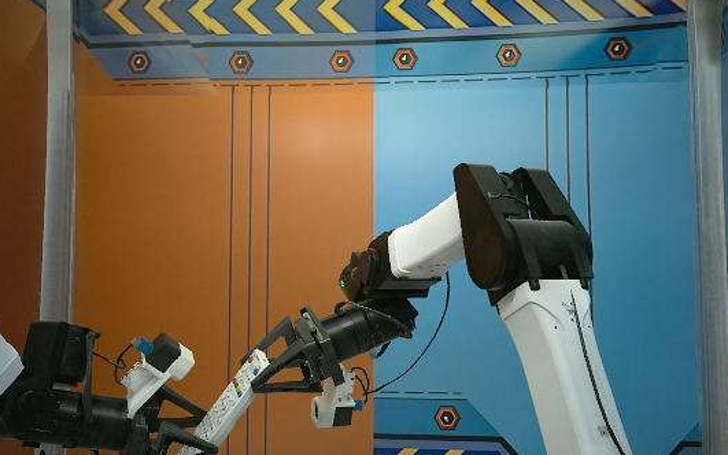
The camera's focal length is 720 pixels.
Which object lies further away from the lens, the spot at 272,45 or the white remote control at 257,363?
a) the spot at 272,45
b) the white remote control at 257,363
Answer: a
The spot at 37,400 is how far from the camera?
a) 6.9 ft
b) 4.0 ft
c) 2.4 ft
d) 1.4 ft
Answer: c
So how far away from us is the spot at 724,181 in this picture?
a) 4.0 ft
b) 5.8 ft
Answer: a
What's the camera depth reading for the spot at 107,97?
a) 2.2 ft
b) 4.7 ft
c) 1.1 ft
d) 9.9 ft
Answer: b
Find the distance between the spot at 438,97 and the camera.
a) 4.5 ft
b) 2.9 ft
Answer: a
